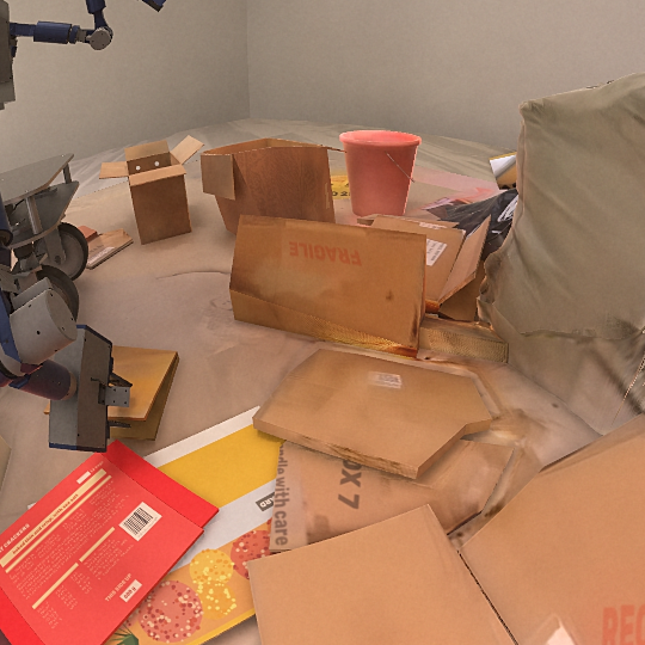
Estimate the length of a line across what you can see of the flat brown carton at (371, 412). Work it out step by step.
Real size: about 31.1 cm
Opposite edges: (272, 392), (468, 433)
Size in pixels = sqrt((468 - 272)^2 + (433 - 392)^2) = 200 px
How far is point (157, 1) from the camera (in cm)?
89.4
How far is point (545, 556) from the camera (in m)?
0.407
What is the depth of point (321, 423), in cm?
58.2
